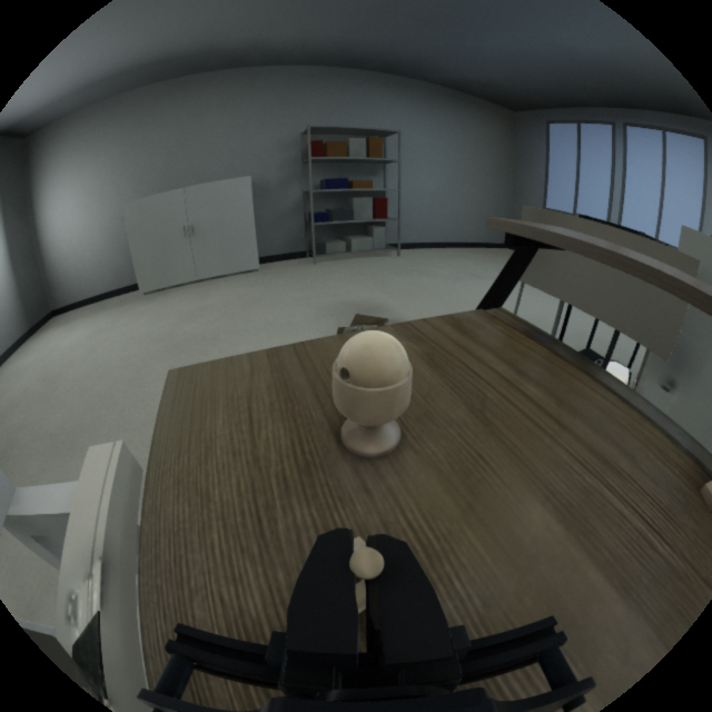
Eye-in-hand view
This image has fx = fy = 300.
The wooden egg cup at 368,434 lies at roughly 0.19 metres from the camera.
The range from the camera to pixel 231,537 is 0.13 metres.
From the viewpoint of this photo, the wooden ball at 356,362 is 0.15 metres away.
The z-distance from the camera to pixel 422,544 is 0.13 metres.
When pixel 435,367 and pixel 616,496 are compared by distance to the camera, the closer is pixel 616,496.
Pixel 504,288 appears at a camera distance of 0.40 metres.
